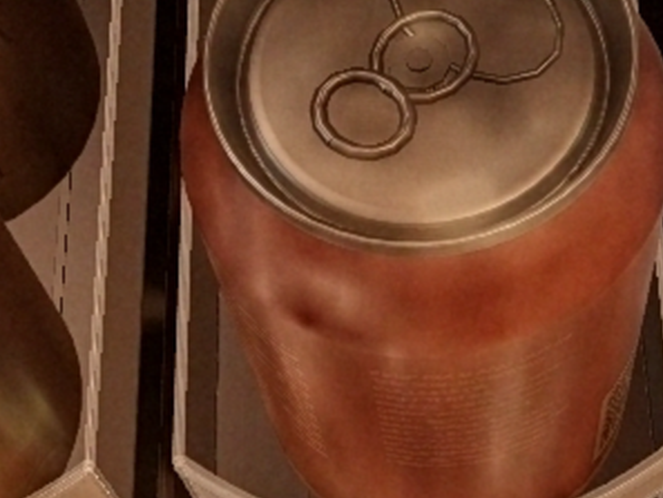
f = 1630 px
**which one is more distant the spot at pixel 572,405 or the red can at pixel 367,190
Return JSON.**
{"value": "spot at pixel 572,405"}

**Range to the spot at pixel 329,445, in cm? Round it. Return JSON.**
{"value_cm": 25}

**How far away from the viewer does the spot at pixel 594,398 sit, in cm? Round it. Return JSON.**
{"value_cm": 24}

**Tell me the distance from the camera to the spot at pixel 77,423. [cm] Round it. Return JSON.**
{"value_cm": 30}

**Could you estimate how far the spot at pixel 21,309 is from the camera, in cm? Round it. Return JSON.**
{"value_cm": 26}

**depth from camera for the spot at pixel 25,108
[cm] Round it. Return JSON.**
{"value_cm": 30}

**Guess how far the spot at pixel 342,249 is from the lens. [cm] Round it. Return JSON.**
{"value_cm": 19}

